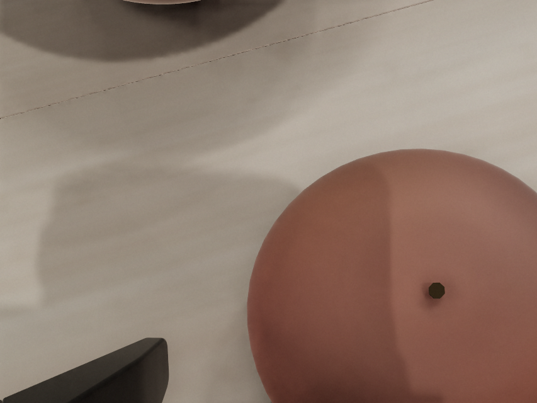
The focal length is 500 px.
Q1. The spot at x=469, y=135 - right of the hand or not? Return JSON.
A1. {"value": true}

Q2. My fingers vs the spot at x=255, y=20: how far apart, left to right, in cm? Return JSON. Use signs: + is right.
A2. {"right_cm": -4}

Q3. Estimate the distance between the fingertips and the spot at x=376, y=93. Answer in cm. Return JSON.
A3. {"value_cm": 10}

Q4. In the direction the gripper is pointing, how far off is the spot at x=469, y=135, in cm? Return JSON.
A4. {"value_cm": 7}

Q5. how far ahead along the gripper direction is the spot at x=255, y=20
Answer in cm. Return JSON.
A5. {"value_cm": 9}

